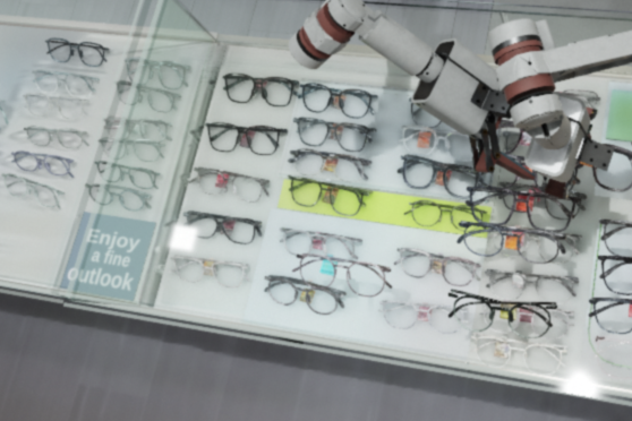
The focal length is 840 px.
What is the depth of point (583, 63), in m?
0.76
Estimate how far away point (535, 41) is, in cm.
75.7
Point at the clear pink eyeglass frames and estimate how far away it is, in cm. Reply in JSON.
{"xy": [624, 359], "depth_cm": 103.8}
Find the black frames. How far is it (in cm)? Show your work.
Position in the image: (557, 214)
Endpoints: (464, 202), (573, 215)
Span in pixels = sqrt((573 - 464)^2 + (215 - 202)^2) = 110 px
Real span ≈ 15.0 cm
Depth = focal length * real span / span in pixels = 840 * 15.0 / 110 = 114.5 cm
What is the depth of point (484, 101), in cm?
99.0
